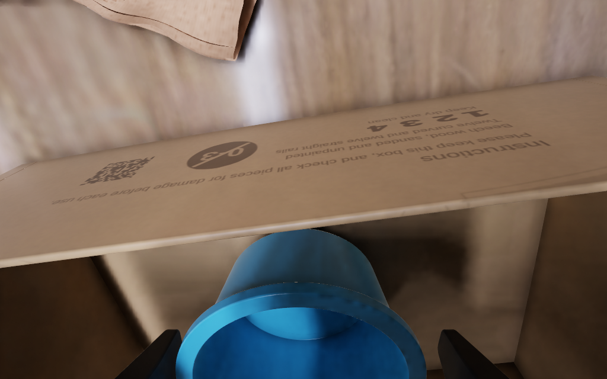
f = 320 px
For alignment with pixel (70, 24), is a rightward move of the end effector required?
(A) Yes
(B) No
B

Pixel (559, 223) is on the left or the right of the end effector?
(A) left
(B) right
B

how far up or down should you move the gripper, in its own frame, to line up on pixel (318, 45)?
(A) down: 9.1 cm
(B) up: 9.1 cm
B

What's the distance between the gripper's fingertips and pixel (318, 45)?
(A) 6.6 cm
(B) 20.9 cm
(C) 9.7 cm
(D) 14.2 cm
C

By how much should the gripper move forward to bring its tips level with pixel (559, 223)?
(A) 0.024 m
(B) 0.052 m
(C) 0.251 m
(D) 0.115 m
A

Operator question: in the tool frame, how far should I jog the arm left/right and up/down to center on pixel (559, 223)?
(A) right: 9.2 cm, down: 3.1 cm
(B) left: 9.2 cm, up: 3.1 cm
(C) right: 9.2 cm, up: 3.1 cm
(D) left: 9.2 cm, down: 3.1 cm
C

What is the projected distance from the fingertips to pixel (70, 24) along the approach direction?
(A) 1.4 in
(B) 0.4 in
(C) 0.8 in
A

